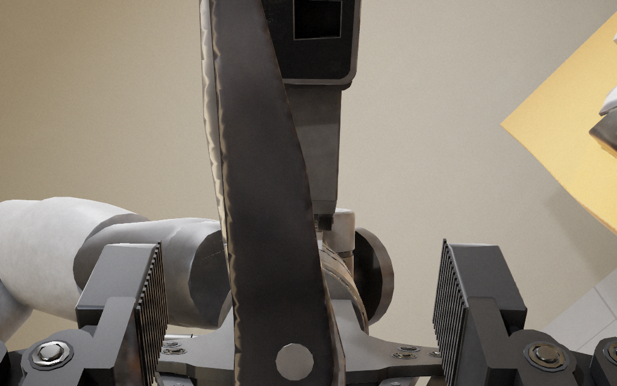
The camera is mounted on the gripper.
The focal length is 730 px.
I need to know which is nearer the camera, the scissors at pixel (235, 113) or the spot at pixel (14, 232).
the scissors at pixel (235, 113)
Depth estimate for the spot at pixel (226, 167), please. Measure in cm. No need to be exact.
11 cm
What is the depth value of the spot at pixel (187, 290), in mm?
410 mm
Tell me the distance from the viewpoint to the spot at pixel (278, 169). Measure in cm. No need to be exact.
11 cm
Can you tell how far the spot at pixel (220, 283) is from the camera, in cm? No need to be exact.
42 cm
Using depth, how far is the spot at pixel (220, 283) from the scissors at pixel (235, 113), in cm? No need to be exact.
32 cm
